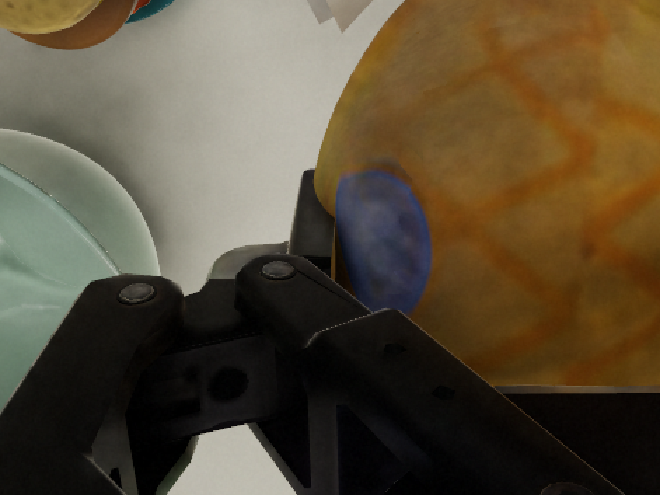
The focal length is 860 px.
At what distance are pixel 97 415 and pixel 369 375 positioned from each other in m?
0.029

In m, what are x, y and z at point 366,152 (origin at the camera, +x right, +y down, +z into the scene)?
(0.006, -0.015, 0.132)

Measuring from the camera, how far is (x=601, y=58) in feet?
0.376

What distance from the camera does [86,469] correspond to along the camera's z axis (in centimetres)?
8.5

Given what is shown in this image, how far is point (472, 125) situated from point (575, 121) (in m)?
0.014

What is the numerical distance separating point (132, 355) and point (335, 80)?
0.262m

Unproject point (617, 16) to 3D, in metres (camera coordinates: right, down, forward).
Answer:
(0.041, -0.033, 0.119)

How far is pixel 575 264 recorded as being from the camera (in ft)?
0.374

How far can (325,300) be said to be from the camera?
112 mm

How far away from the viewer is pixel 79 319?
0.110 meters

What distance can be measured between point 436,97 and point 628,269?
0.120 ft

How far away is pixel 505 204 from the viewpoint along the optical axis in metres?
0.116

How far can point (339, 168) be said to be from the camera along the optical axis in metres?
0.137

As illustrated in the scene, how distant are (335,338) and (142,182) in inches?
12.51

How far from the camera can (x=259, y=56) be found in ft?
1.160

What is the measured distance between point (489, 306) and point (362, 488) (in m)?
0.031

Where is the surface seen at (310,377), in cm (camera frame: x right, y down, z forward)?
(-0.2, 1.5, 10.2)

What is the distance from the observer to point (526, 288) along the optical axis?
0.382 ft
